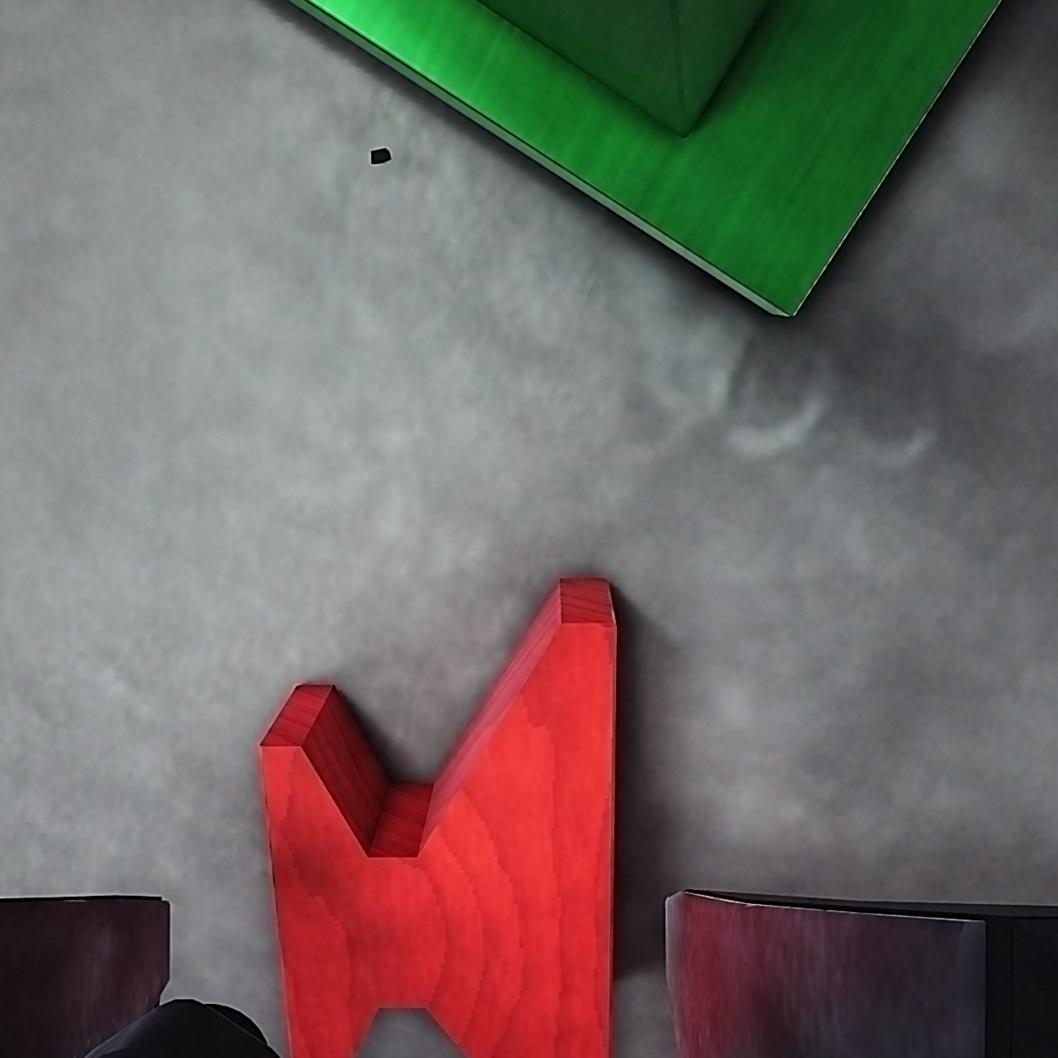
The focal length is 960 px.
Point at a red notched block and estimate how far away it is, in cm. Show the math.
Position in the image: (493, 899)
Opposite edges: (270, 851), (614, 855)
Size in pixels = sqrt((614 - 270)**2 + (855 - 851)**2) = 344 px
True size ~ 4.2 cm
Depth = focal length * true size / size in pixels = 960 * 4.2 / 344 = 11.7 cm
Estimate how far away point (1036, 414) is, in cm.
12.0
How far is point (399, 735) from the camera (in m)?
0.133
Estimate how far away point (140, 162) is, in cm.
11.3
